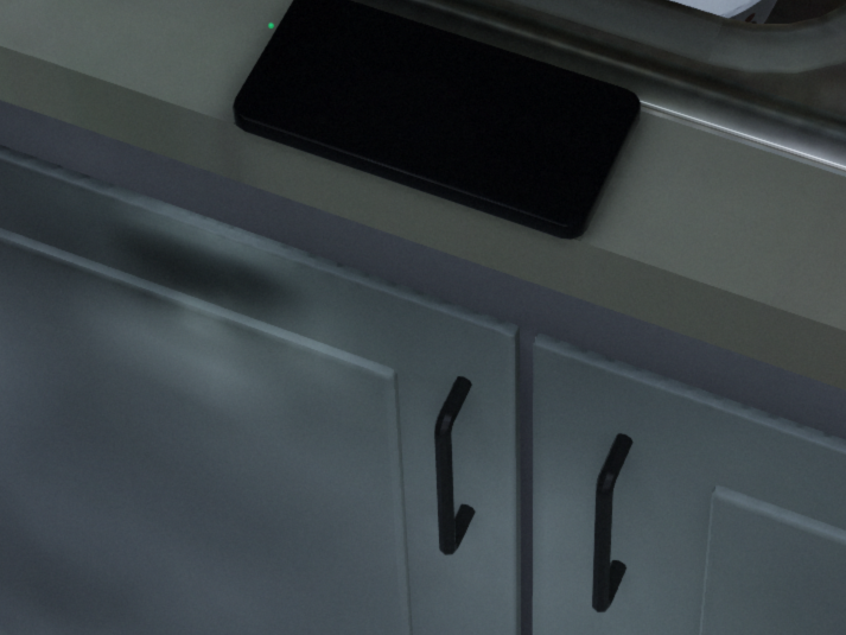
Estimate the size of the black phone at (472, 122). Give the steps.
Real span ≈ 15.5 cm
Endpoints: (263, 52), (615, 171)
Span in the image = √((615 − 263)² + (171 − 52)²) = 372 px
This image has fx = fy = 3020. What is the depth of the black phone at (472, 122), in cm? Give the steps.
Distance = focal length × real span ÷ span in the image = 3020 × 15.5 ÷ 372 = 125.8 cm
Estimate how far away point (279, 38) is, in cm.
125.3
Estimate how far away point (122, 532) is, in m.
1.584
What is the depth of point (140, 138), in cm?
127.6
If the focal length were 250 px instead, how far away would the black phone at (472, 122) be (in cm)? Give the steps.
Distance = focal length × real span ÷ span in the image = 250 × 15.5 ÷ 372 = 10.4 cm
